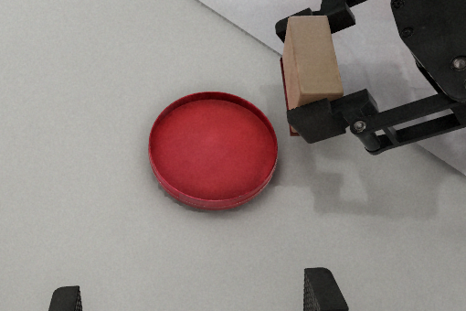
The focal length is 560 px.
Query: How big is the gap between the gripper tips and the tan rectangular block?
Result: Approximately 114 mm
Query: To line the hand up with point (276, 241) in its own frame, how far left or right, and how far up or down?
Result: 43 mm right / 29 mm down
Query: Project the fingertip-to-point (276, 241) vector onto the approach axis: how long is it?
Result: Approximately 73 mm
